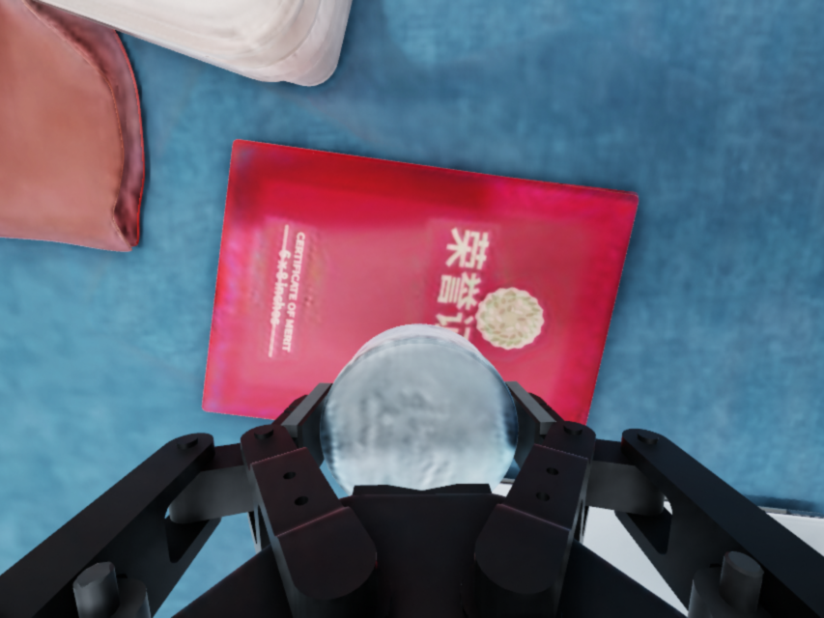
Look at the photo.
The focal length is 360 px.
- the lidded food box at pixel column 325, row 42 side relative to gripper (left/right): left
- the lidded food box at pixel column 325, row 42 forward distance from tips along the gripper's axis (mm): 48
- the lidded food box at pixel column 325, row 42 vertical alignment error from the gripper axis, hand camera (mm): 157 up
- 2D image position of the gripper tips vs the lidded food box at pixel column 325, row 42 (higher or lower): lower
